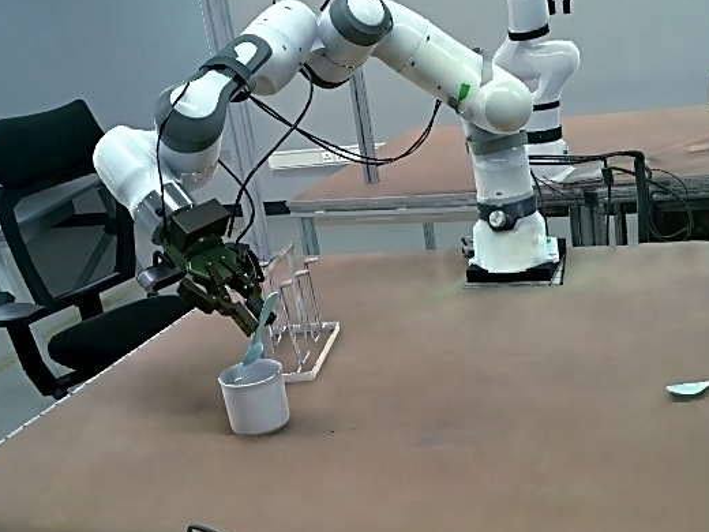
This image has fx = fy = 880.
Which has the lower depth value, the white cup rack at column 291, row 255 or the office chair at column 93, row 244? the white cup rack
The surface at column 601, row 456: less than 2 meters from camera? yes
Which is further off, the surface at column 89, row 153 or the surface at column 51, row 434? the surface at column 89, row 153
depth from camera for the surface at column 443, row 430 1.21 meters
Camera-to-surface at column 430, row 277 range? 1.87 meters
